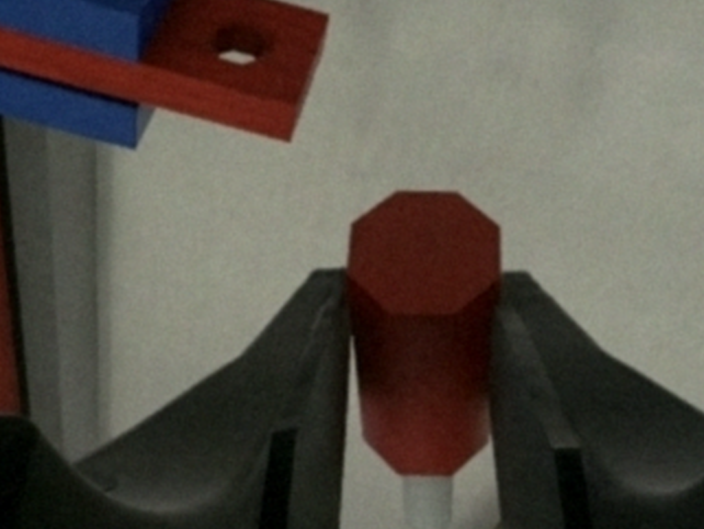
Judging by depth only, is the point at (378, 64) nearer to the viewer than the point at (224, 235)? Yes
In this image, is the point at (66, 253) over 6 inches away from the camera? Yes
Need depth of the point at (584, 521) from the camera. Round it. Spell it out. Three inches
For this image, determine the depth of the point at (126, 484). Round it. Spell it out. Three inches
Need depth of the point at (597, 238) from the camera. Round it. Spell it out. Eleven inches
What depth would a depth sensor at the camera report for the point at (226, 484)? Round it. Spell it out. Three inches
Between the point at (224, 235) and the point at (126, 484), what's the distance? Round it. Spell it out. Ten inches
